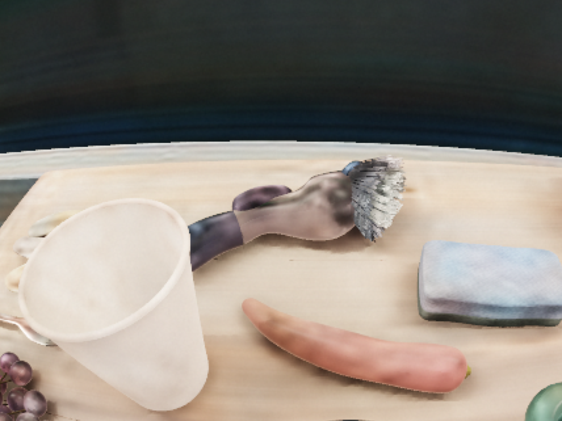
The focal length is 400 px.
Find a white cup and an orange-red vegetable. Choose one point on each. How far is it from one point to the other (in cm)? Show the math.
White cup: at (142, 281), depth: about 22.6 cm
Orange-red vegetable: at (388, 362), depth: about 22.0 cm
Gap in the image plane: about 15.5 cm
Depth gap = 22.6 - 22.0 = 0.6 cm
Straight-line distance = sqrt(gap in the image plane^2 + depth gap^2) = sqrt(15.5^2 + 0.6^2) = 15.5 cm
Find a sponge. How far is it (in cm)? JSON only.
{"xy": [520, 289], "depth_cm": 25.5}
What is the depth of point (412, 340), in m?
0.259
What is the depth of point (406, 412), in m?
0.220
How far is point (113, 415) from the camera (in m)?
0.210
